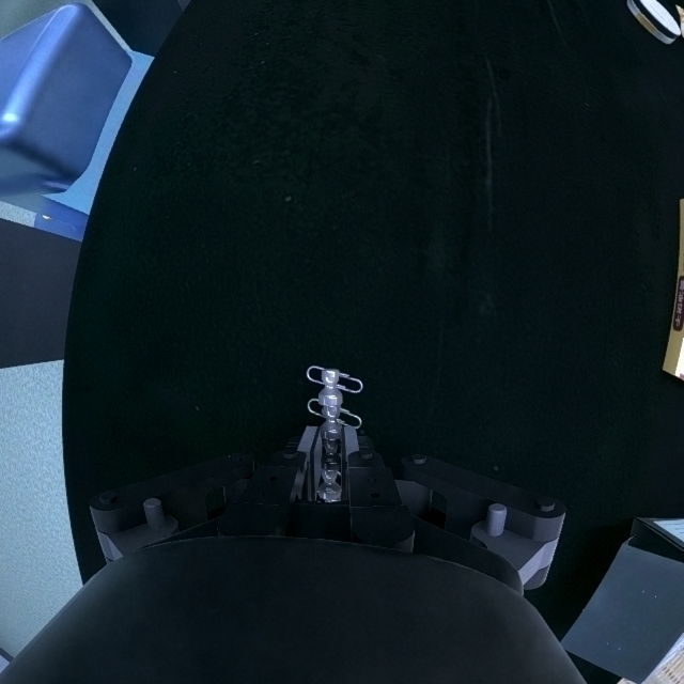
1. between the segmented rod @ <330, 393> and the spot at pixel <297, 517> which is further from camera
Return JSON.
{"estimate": "segmented rod @ <330, 393>"}
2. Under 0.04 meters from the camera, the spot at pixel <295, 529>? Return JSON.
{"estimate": false}
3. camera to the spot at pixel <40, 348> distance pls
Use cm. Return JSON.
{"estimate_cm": 27.3}
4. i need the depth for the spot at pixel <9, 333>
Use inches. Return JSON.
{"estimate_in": 8.8}
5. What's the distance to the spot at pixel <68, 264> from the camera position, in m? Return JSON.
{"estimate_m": 0.296}
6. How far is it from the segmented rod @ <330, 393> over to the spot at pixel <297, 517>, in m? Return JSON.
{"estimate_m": 0.078}
